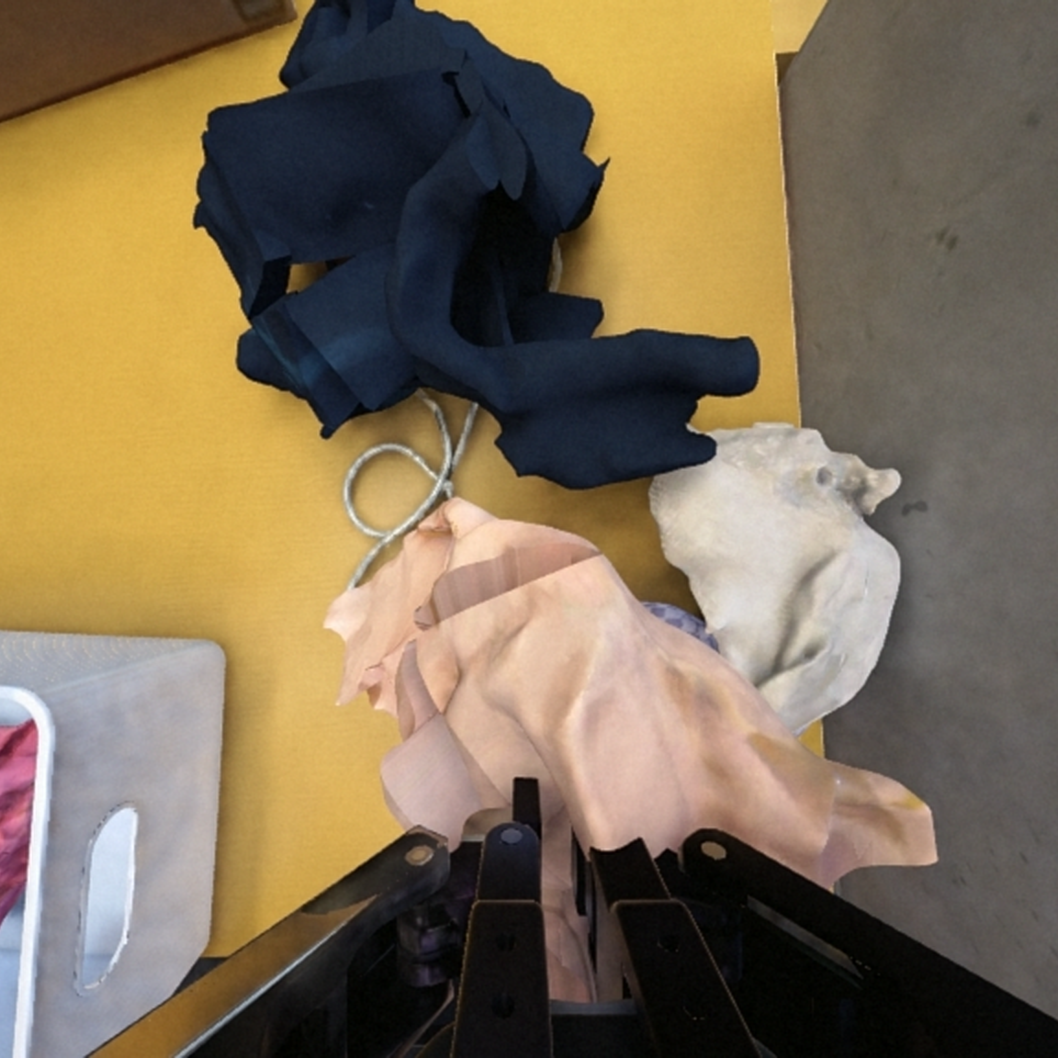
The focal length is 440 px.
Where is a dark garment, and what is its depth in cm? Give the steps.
Position in the image: (416, 129)
Edges: (248, 103), (700, 464)
Apparent span = sqrt((700 - 248)^2 + (464 - 103)^2) = 578 px
Physical span ≈ 30.5 cm
Distance from the camera = focal length * physical span / apparent span = 440 * 30.5 / 578 = 23.2 cm
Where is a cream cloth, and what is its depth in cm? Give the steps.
Position in the image: (759, 535)
Edges: (732, 430), (870, 671)
Apparent span = sqrt((870 - 732)^2 + (671 - 430)^2) = 278 px
Physical span ≈ 18.1 cm
Distance from the camera = focal length * physical span / apparent span = 440 * 18.1 / 278 = 28.6 cm
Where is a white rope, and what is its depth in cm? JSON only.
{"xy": [450, 461], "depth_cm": 38.6}
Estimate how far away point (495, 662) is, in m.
0.120
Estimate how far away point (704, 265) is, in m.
0.394
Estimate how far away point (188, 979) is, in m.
1.102
